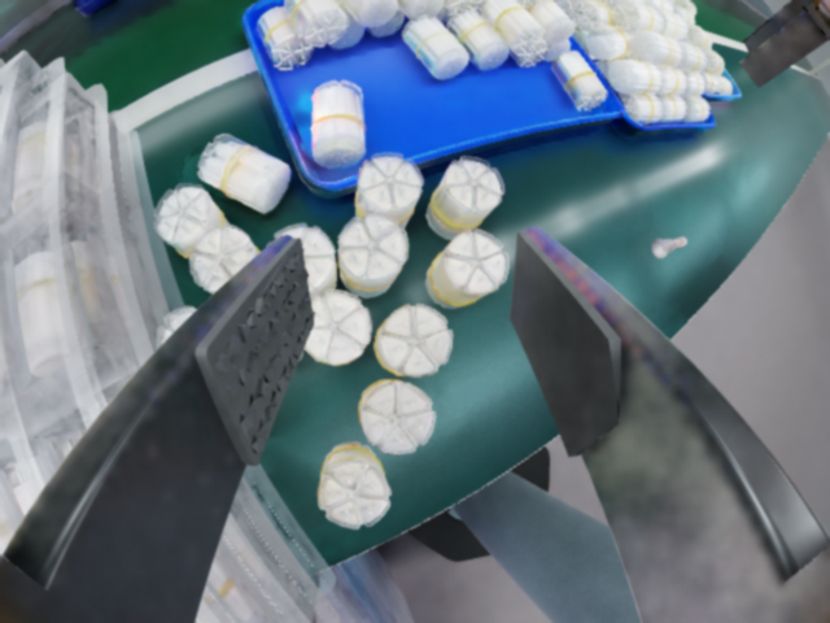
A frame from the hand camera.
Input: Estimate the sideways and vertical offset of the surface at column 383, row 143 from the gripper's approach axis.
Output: 0.022 m left, 0.025 m up.
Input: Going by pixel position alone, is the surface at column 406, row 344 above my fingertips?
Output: No.
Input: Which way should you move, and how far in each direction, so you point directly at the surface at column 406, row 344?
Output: 0.003 m left, 0.073 m down.
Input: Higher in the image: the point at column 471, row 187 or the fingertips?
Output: The point at column 471, row 187.
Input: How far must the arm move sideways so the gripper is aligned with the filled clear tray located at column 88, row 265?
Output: 0.161 m left.
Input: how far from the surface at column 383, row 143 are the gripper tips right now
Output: 0.218 m.
